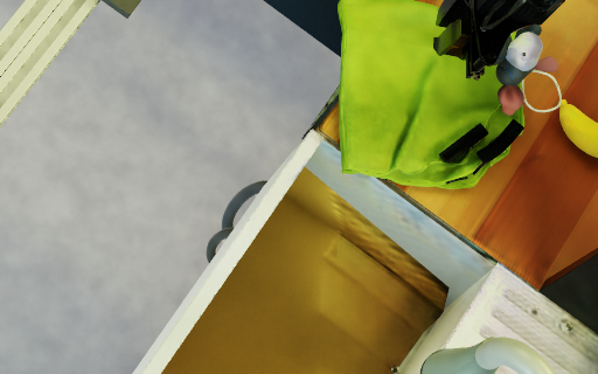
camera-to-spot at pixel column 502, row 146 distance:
1.66 m
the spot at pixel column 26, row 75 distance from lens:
1.57 m
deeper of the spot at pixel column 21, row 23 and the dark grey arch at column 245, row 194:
the dark grey arch at column 245, row 194
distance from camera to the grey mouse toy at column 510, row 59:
1.63 m
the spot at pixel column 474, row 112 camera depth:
1.67 m
